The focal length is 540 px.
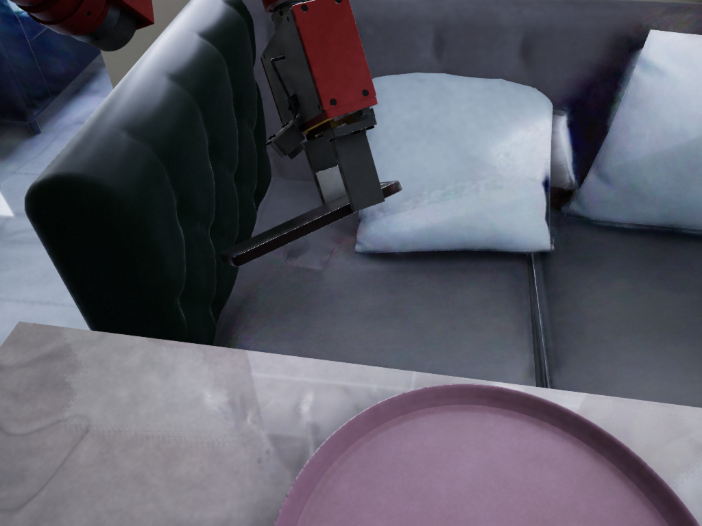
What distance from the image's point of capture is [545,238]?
108.5cm

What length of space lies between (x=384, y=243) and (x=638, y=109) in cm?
54.0

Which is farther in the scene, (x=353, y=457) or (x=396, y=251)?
(x=396, y=251)

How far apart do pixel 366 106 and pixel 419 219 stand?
0.667m

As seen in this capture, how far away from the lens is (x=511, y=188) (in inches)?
42.21

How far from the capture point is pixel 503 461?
18.92 inches

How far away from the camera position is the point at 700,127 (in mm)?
982

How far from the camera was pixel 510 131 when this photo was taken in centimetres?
109.0

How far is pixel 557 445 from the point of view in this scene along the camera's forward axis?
0.492 metres

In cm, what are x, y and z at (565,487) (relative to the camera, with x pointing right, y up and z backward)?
(18.5, -19.4, -46.5)

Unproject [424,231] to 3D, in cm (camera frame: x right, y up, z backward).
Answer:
(14.6, 6.3, -106.6)

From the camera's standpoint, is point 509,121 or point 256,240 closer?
point 256,240

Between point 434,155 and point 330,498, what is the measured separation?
76.6cm

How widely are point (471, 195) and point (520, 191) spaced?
0.329 feet

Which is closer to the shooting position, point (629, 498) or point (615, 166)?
point (629, 498)

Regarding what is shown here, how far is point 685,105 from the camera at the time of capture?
979 mm

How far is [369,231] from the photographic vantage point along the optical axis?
1.076 m
